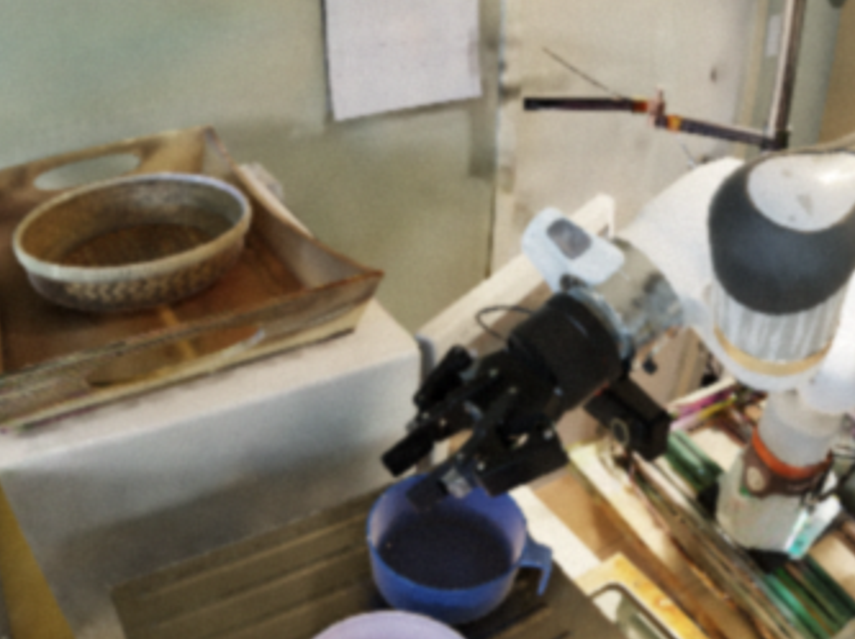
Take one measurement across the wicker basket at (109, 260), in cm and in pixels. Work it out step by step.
True size ≈ 22.8 cm
Edge pixels: (20, 261), (248, 223)
Apparent size = sqrt((248 - 20)^2 + (261 - 223)^2) = 231 px
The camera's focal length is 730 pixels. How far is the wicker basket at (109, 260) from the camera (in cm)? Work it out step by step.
Depth = focal length * true size / apparent size = 730 * 22.8 / 231 = 72.1 cm
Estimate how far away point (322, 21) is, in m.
1.101
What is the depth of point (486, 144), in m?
1.369
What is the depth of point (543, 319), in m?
0.480
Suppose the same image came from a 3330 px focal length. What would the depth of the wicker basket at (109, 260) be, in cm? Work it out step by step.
Depth = focal length * true size / apparent size = 3330 * 22.8 / 231 = 328.7 cm
